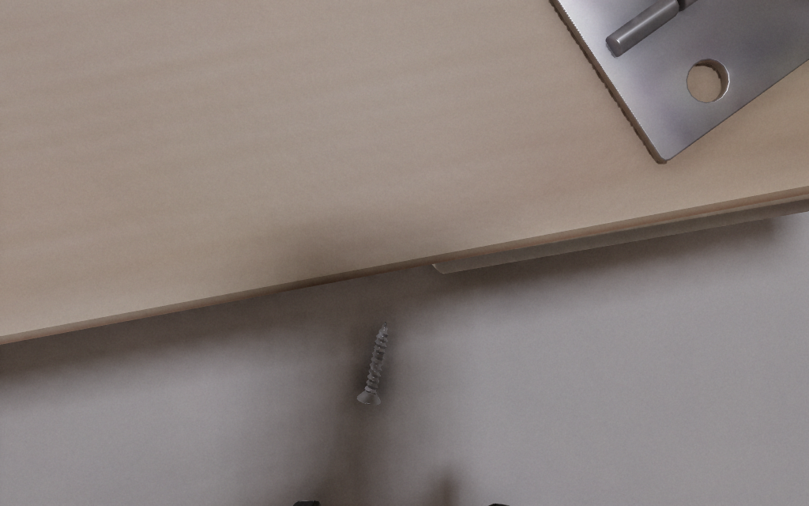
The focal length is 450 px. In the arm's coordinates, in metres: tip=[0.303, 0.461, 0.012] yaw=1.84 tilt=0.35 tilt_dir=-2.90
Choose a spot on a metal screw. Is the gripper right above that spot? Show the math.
Metal screw: at (375, 364)
Where the gripper would land: (402, 439)
Offset right in the picture ~ -0.008 m
Offset up in the picture ~ 0.022 m
Picture right, in the arm's axes = (cos(yaw), sin(yaw)) = (cos(1.84), sin(1.84)) = (-0.266, 0.964)
Picture up, in the arm's axes = (-sin(yaw), cos(yaw)) = (-0.964, -0.266)
Move = offset right * picture right + offset up * picture up = -0.008 * (-0.266, 0.964) + 0.022 * (-0.964, -0.266) = (-0.019, -0.014) m
New position = tip + move = (0.303, 0.461) + (-0.019, -0.014) = (0.284, 0.447) m
Distance to move = sqrt((-0.019)**2 + (-0.014)**2) = 0.024 m
Lined up (within 0.02 m)? 0.024 >= 0.02, so no
